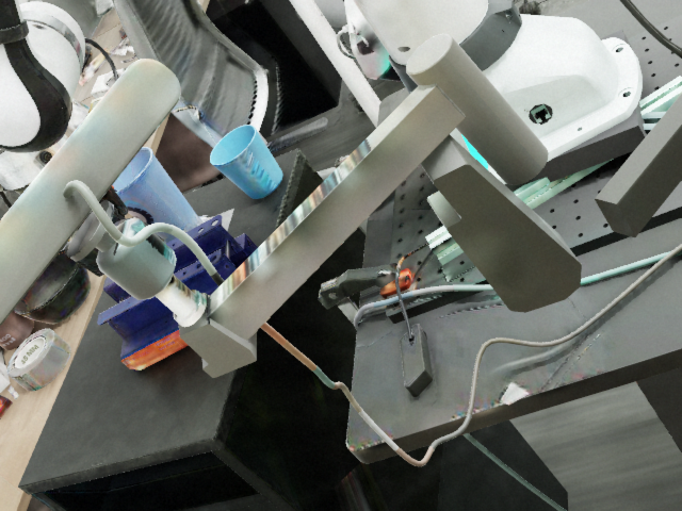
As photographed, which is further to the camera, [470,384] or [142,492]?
[142,492]

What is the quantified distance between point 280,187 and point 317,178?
0.089 meters

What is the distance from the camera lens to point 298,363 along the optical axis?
1303 millimetres

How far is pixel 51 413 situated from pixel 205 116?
1423 millimetres

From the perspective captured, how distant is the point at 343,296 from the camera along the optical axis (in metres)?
1.090

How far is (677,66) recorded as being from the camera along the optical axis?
41.98 inches

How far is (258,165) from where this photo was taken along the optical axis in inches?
54.31

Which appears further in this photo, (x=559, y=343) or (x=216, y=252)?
(x=216, y=252)

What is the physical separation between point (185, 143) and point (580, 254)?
84.47 inches

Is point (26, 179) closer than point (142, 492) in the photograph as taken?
Yes

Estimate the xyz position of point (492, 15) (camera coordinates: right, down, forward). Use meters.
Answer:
(0.145, -0.229, 0.973)

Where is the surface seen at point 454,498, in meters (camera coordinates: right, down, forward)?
(0.175, 0.375, 1.570)

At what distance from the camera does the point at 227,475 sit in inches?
49.12

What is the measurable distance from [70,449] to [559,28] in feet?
2.509

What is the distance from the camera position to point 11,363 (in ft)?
6.425

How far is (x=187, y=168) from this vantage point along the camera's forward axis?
112.96 inches

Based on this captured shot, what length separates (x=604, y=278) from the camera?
92.9 cm
